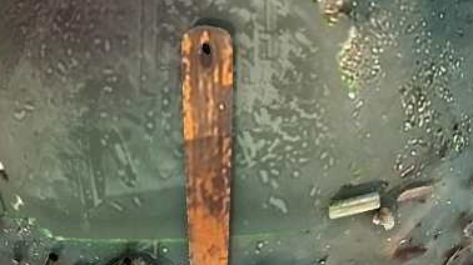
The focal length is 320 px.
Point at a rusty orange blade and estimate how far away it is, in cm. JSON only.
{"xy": [205, 143], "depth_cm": 14.9}
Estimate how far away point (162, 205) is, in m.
0.16
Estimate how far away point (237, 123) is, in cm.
14.8
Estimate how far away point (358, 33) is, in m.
0.13
